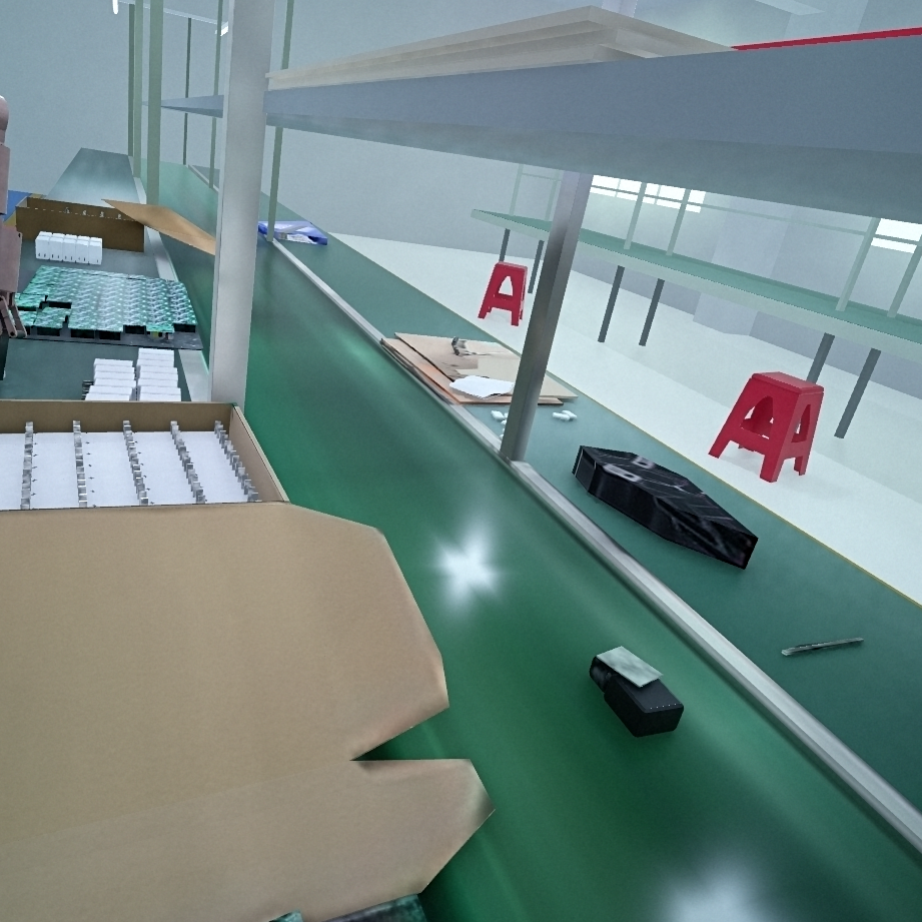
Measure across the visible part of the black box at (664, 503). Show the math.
Actual span: about 27.2 cm
Endpoints: (575, 458), (754, 548)
Apparent span = sqrt((754 - 575)^2 + (548 - 458)^2) = 200 px
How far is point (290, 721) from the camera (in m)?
0.478
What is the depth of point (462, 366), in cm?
146.1
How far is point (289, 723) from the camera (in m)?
0.477
